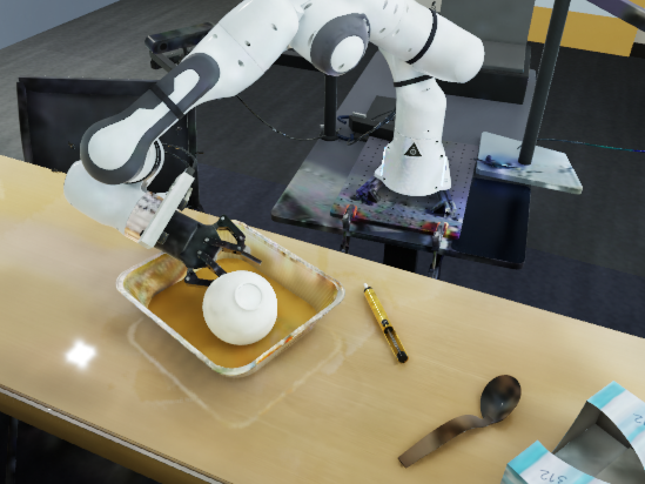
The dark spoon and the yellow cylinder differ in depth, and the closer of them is the dark spoon.
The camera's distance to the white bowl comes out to 0.992 m.
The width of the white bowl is 0.120 m.
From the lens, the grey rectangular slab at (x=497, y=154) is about 1.697 m away.
